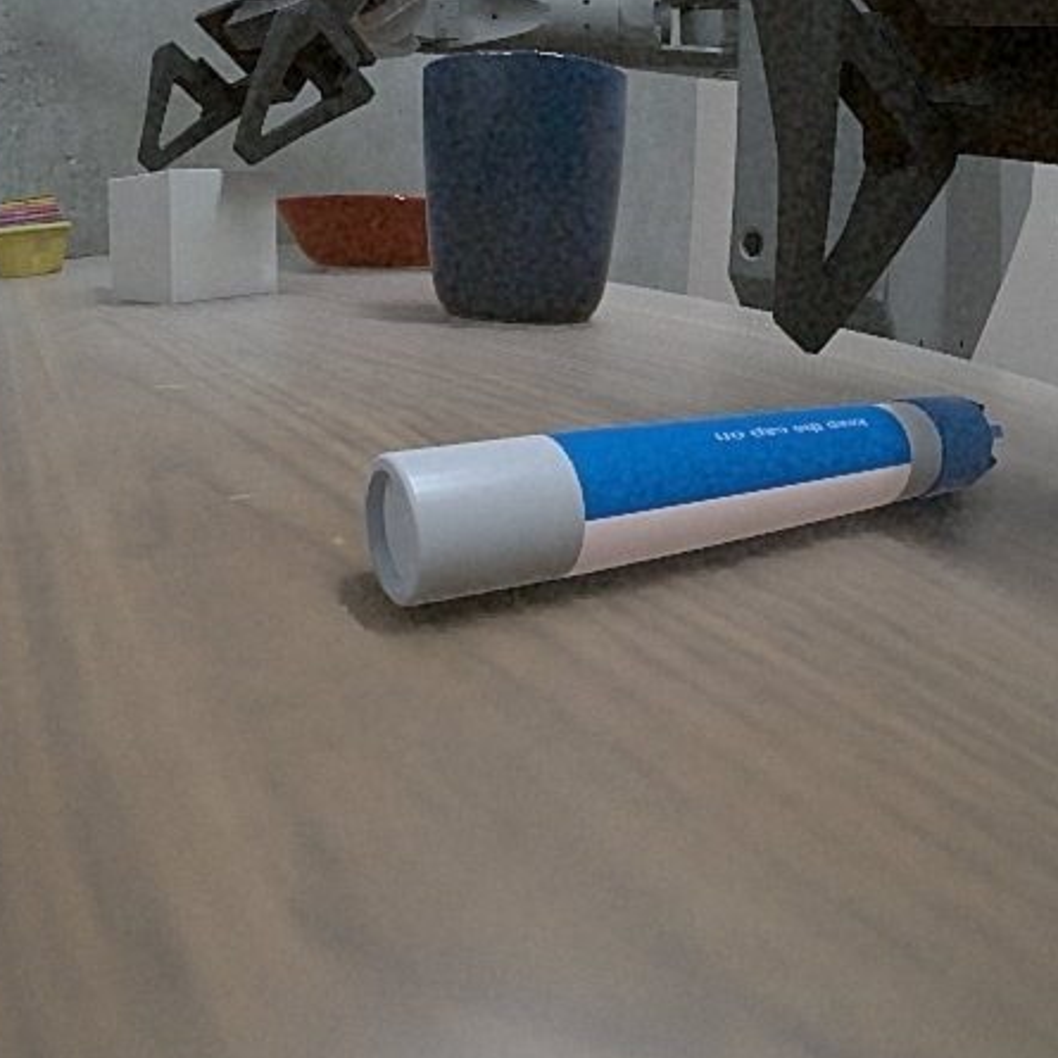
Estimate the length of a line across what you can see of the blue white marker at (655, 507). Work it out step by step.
True span ≈ 1.6 cm
Edge pixels: (645, 423), (661, 555)
Span in the image = sqrt((661 - 645)^2 + (555 - 423)^2) = 133 px
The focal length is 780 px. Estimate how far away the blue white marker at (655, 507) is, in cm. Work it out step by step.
Distance from the camera = focal length * true span / span in the image = 780 * 1.6 / 133 = 9.4 cm
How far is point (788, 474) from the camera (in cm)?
9.3
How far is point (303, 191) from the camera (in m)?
1.10
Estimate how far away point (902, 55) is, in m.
0.13
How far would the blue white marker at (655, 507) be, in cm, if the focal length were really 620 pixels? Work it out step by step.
Distance from the camera = focal length * true span / span in the image = 620 * 1.6 / 133 = 7.5 cm
